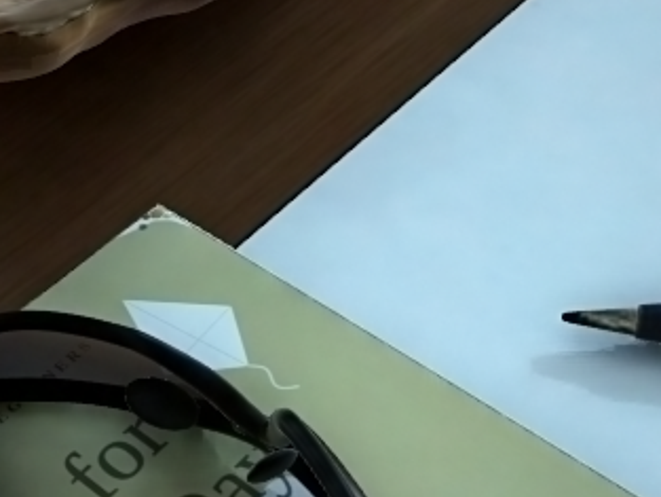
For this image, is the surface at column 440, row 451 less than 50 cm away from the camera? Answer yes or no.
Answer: yes
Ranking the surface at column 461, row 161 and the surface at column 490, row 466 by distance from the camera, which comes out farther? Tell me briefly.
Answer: the surface at column 461, row 161
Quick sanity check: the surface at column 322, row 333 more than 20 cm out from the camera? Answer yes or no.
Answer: yes
